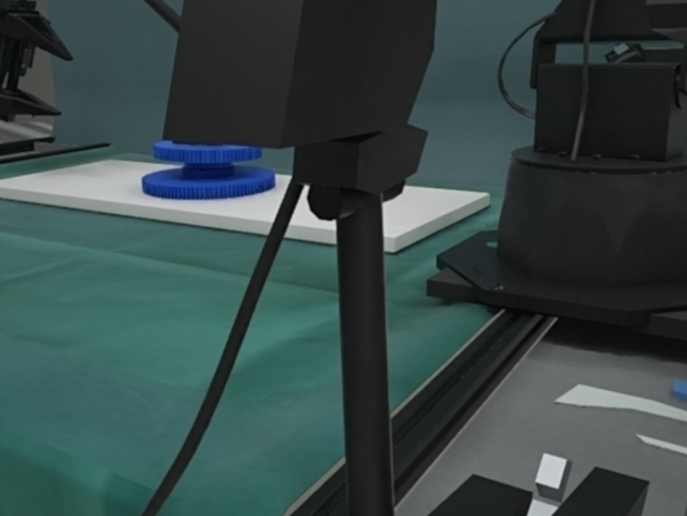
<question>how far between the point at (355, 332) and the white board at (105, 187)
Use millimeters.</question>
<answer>Taking depth into account, the point at (355, 332) and the white board at (105, 187) are 718 mm apart.</answer>
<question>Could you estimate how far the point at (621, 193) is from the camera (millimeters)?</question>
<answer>By my estimate, the point at (621, 193) is 492 mm from the camera.</answer>
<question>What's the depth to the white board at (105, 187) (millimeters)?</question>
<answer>From the lens, the white board at (105, 187) is about 914 mm away.</answer>
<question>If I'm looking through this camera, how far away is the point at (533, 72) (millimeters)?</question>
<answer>From where the picture was taken, the point at (533, 72) is about 554 mm away.</answer>
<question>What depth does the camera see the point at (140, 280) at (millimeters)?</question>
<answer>The z-distance from the camera to the point at (140, 280) is 616 mm.</answer>
